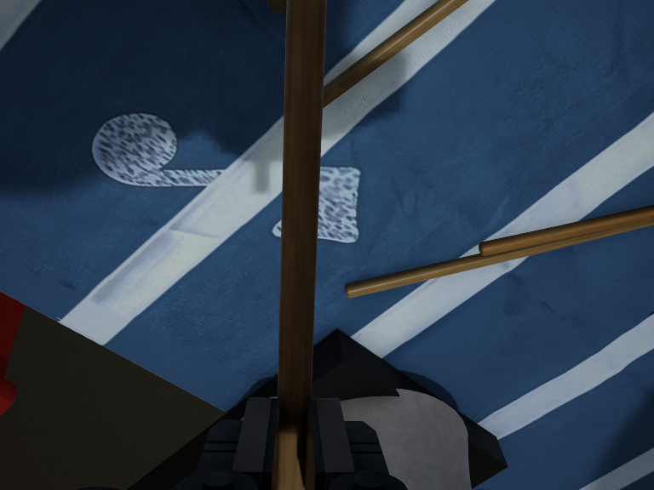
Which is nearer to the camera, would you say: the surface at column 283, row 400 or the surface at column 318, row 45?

the surface at column 318, row 45

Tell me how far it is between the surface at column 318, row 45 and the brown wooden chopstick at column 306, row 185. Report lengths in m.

0.025 meters

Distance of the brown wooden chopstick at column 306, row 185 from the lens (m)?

0.132 meters

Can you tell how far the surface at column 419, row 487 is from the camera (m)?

0.392 meters

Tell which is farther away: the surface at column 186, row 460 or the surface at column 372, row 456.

the surface at column 186, row 460

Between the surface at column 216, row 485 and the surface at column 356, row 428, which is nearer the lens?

the surface at column 216, row 485

